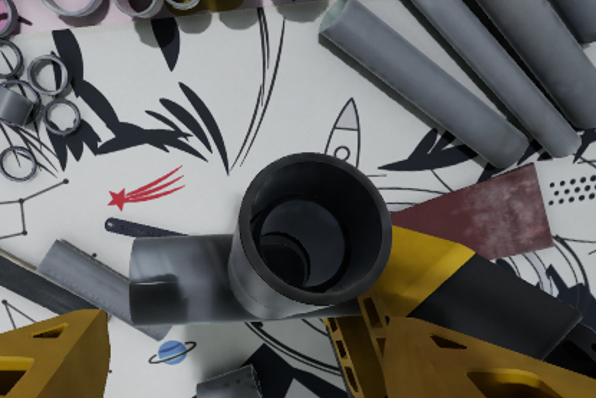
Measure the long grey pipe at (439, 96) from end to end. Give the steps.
Actual size ≈ 14.2 cm
Opposite edges: (330, 9), (518, 159)
Apparent size = √((518 - 330)² + (159 - 9)²) = 241 px
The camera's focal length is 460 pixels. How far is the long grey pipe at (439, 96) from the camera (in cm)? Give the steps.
Depth = focal length · actual size / apparent size = 460 · 14.2 / 241 = 27.1 cm
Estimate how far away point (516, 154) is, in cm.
27.1
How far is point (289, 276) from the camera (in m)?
0.192
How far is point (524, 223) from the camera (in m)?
0.307
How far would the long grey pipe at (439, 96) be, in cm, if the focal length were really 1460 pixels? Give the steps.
Depth = focal length · actual size / apparent size = 1460 · 14.2 / 241 = 86.0 cm
